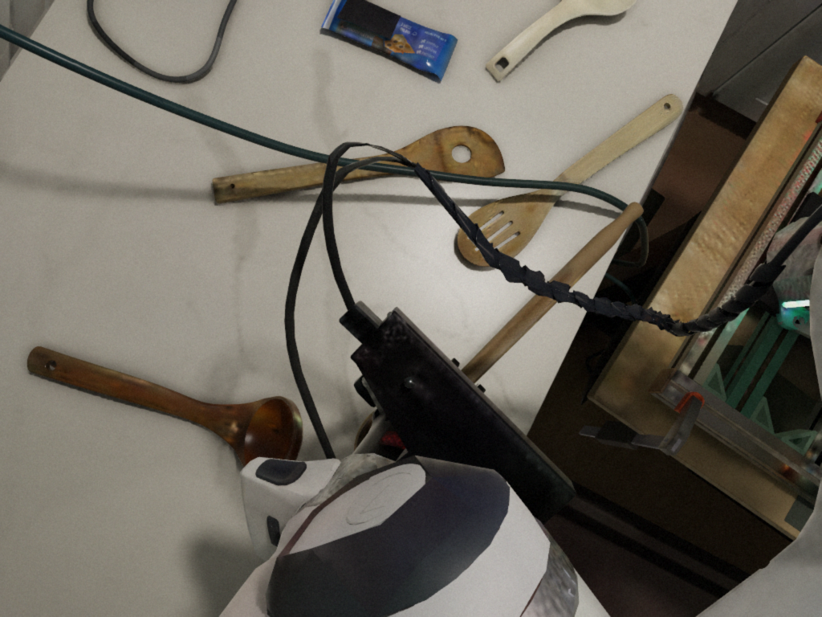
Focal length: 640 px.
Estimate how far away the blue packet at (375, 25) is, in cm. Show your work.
Real size ≈ 13.6 cm
Edges: (330, 5), (450, 59)
Apparent size = √((450 - 330)² + (59 - 5)²) = 132 px
Depth = focal length · real size / apparent size = 640 · 13.6 / 132 = 65.9 cm
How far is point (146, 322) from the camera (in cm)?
62.2
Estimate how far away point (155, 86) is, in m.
0.65
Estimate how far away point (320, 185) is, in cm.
65.4
